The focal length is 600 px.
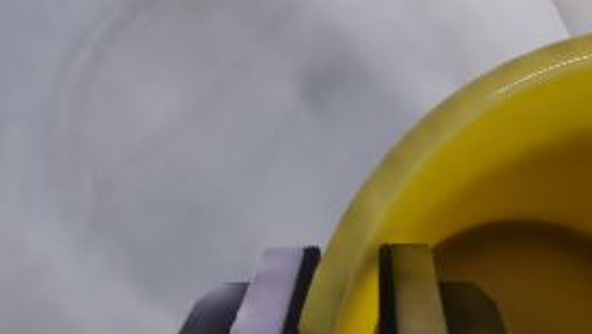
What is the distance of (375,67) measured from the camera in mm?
186

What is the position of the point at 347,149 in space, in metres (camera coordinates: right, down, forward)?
(0.016, -0.005, 0.182)

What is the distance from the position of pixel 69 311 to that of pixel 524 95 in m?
0.133

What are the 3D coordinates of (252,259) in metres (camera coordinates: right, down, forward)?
(-0.012, 0.026, 0.174)

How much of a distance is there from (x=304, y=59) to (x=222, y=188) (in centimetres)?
4.6

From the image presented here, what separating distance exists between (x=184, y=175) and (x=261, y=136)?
0.024 meters

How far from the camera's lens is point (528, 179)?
0.347 ft

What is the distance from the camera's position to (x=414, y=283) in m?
0.064

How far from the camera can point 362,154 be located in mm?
182

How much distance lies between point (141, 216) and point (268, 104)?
0.155ft

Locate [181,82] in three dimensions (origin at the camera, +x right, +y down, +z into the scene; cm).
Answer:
(-3.2, -2.4, 17.9)

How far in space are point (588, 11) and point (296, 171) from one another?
121 mm

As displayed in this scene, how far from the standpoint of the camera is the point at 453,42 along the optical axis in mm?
187

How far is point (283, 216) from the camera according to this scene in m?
0.177

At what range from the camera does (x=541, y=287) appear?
5.42 inches

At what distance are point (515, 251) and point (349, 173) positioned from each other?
0.188 feet

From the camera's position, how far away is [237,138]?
17.9cm

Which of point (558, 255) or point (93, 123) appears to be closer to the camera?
point (558, 255)

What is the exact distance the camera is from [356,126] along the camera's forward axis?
18.3 cm
